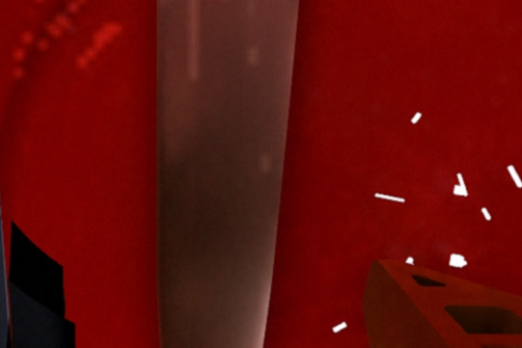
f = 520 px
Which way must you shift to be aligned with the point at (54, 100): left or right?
left
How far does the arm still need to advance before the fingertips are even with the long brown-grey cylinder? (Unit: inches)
0.6
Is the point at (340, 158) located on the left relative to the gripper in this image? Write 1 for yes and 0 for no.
0
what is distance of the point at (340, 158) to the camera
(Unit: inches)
5.2
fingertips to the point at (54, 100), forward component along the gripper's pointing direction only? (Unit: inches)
1.9
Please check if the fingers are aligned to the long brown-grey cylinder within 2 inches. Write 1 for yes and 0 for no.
1
